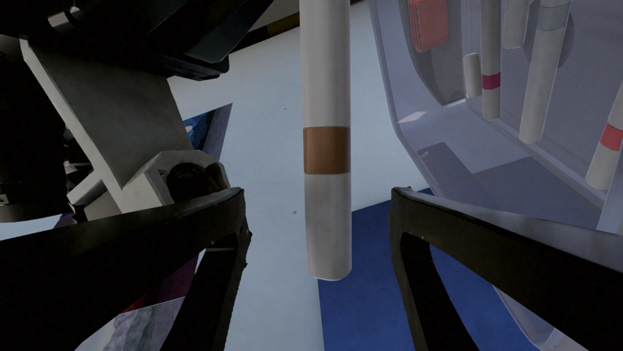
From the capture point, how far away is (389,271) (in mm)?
296

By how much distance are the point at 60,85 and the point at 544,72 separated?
0.244m

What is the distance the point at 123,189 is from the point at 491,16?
10.15 inches

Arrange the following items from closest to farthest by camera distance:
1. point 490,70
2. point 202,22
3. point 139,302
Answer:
1. point 202,22
2. point 490,70
3. point 139,302

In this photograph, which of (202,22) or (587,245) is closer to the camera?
(587,245)

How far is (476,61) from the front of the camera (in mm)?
259

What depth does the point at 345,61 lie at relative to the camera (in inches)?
2.94

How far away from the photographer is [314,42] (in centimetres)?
7.3

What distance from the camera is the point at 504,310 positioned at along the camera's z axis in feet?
0.780

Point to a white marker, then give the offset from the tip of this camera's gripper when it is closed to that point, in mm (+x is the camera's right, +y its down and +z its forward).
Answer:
(323, 191), offset (1, -5, -5)

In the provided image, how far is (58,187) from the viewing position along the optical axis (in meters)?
0.146

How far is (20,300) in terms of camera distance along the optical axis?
20mm

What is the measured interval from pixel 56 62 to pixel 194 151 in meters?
0.052

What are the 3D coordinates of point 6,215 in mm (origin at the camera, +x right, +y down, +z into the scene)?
(-149, 19, 141)

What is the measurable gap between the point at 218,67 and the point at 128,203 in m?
0.073

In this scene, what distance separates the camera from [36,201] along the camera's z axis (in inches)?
5.59

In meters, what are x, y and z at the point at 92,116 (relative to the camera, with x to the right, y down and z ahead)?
(-0.074, -0.020, 0.098)

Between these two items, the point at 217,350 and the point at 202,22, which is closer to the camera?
the point at 217,350
